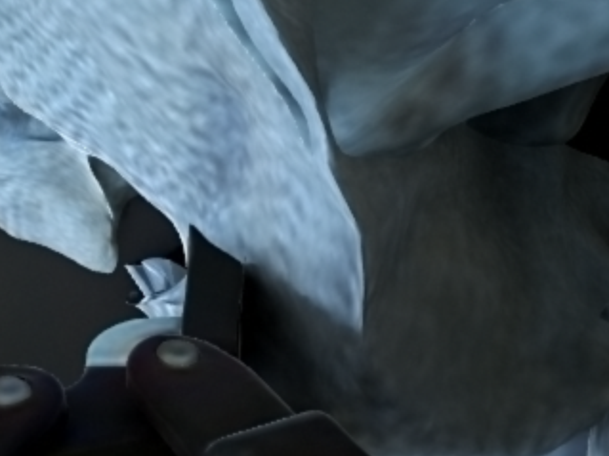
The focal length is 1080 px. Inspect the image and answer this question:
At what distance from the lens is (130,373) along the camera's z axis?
0.12 m

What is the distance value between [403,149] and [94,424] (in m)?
0.05

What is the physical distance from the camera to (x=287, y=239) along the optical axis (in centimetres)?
13.3

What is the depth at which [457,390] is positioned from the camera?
0.453 ft

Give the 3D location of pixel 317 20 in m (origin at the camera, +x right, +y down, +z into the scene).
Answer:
(0.001, -0.024, 0.126)

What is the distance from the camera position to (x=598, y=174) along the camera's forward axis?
17.4 centimetres

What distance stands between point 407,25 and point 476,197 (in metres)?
0.04

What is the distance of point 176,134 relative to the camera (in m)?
0.15

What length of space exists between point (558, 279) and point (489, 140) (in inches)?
1.00

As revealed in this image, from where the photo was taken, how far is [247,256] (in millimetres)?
146

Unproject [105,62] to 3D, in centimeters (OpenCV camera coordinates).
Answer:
(-2.8, -2.3, 15.1)

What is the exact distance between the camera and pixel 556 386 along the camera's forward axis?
0.486 ft

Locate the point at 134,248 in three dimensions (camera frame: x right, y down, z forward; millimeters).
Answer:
(-34, 4, 217)

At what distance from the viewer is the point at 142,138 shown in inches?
6.15

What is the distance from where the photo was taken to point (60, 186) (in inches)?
8.35
